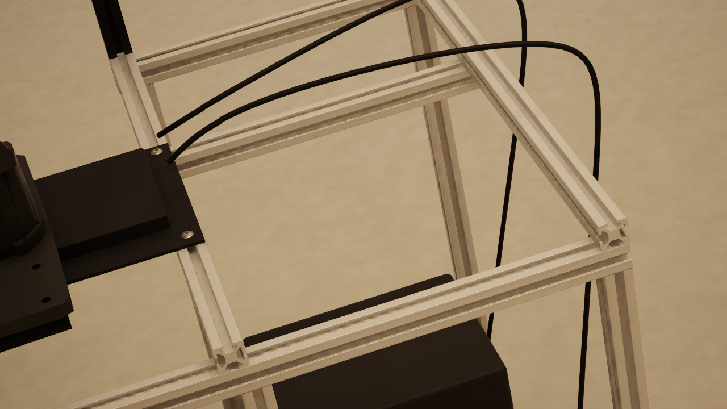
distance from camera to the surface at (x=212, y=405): 207cm
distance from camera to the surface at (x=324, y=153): 250cm
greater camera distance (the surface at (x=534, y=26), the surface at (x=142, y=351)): the surface at (x=534, y=26)
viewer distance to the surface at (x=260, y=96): 267cm
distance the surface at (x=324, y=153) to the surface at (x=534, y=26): 43cm
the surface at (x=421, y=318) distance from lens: 110cm
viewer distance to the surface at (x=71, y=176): 125cm
